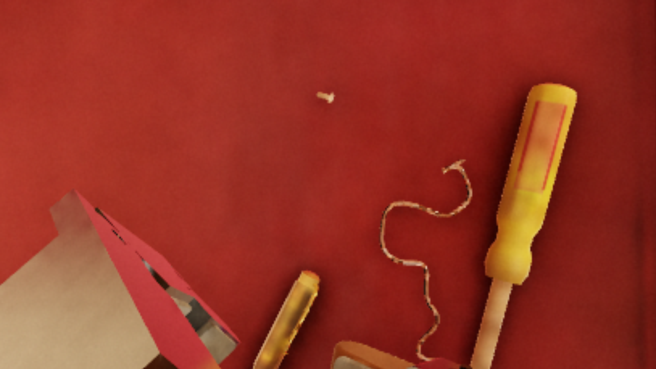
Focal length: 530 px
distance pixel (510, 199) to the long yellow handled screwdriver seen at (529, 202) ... 0.3 inches
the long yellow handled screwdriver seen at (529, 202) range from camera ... 9.5 inches
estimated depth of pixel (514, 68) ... 10.2 inches
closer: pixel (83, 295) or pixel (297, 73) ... pixel (83, 295)
